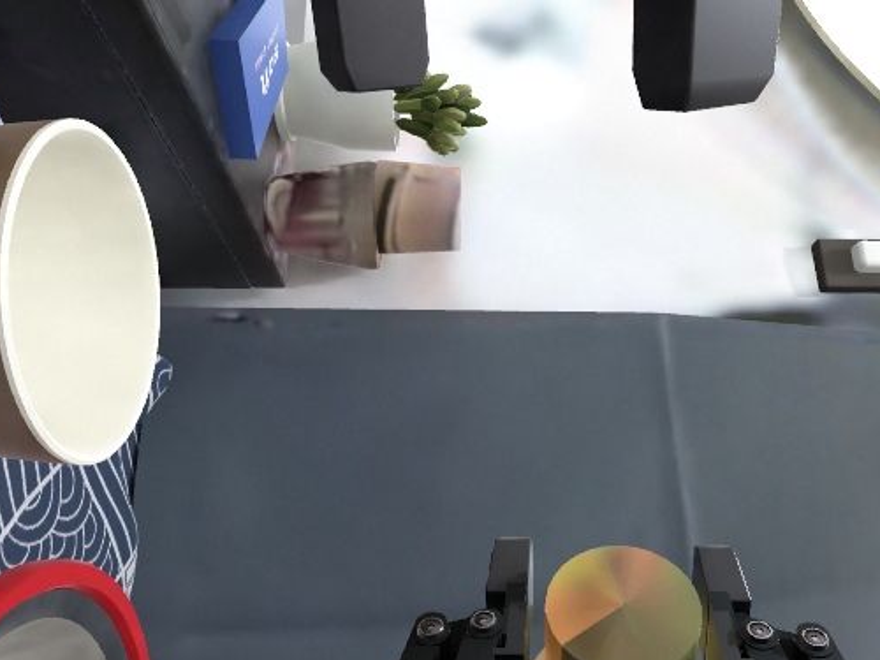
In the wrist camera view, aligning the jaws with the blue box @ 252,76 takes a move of sixteen centimetres left and eight centimetres up.
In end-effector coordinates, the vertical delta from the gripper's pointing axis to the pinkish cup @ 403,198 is one centimetre up.
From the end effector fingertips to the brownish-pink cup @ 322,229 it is thirty-three centimetres.
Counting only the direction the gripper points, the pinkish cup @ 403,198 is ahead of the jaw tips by thirty-one centimetres.
